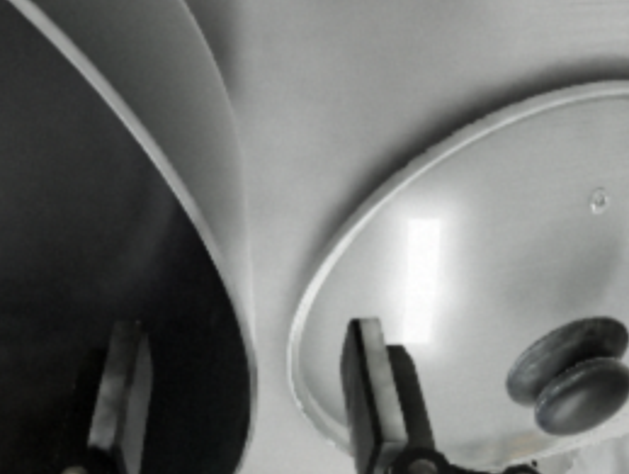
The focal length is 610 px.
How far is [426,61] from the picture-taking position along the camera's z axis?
19.0cm

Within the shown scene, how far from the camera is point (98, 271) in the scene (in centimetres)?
22.8

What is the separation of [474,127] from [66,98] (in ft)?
0.44

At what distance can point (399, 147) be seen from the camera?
0.689 ft

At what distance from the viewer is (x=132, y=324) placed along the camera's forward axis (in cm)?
13.1

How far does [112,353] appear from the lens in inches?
4.86

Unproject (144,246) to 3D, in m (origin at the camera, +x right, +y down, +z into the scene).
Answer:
(-0.064, 0.004, 0.223)

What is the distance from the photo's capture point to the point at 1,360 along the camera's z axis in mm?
245

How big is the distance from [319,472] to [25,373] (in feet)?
0.61

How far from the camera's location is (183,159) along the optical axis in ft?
0.29

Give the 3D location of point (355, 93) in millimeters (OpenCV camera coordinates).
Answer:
(14, -46, 195)

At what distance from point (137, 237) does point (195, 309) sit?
0.118ft

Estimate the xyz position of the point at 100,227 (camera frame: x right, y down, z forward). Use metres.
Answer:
(-0.079, -0.003, 0.215)

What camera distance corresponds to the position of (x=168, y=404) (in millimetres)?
200

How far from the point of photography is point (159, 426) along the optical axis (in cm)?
19.8
